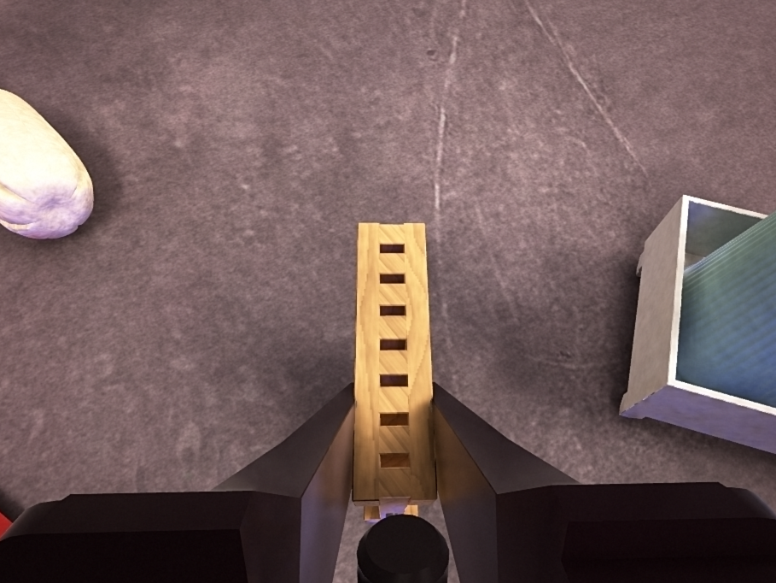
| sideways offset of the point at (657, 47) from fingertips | right: 202 mm |
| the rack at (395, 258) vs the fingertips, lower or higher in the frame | higher |
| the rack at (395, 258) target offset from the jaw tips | right: 2 mm, up: 36 mm, forward: 20 mm |
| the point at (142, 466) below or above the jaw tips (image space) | below |
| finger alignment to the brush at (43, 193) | left: 166 mm, up: 38 mm |
